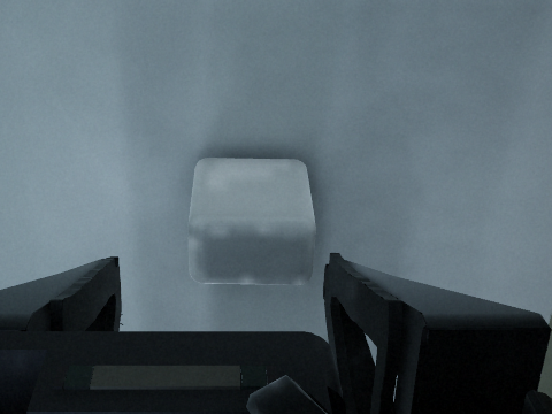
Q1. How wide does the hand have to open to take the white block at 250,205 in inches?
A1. 1.3 in

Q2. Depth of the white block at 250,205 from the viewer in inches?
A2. 8.2 in

